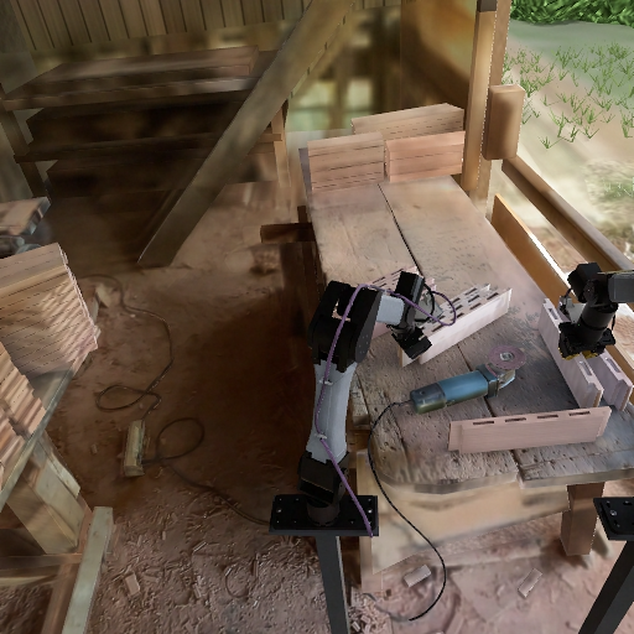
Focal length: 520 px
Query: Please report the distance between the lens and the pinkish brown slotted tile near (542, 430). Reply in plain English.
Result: The pinkish brown slotted tile near (542, 430) sits 1.07 m from the camera.
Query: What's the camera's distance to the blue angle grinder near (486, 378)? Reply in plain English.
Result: The blue angle grinder near (486, 378) has a depth from the camera of 1.19 m.
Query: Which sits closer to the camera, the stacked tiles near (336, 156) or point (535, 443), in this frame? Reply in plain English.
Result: Of point (535, 443) and the stacked tiles near (336, 156), the one nearer the lens is point (535, 443).
